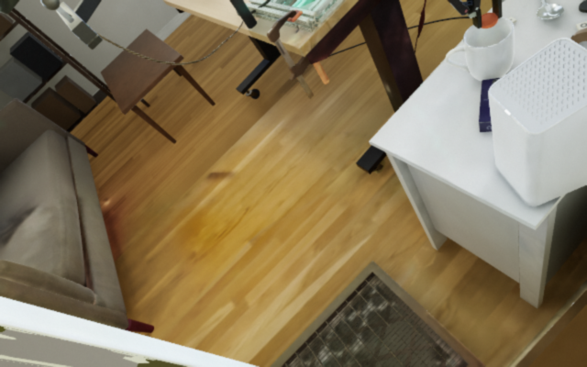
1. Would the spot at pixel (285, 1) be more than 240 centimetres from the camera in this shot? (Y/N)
N
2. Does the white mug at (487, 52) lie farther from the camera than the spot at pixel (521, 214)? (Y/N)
Y
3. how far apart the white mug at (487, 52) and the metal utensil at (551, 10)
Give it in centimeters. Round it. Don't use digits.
twenty-three centimetres
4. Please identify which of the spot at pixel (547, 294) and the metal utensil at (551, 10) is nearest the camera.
the metal utensil at (551, 10)
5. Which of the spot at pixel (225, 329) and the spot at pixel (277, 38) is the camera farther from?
the spot at pixel (225, 329)
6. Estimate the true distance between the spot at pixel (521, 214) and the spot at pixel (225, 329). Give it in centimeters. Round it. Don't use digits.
one hundred twenty-three centimetres
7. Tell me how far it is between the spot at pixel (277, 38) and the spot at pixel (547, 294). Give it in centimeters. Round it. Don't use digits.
one hundred four centimetres
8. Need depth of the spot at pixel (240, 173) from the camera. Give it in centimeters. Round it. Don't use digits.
one hundred ninety-one centimetres
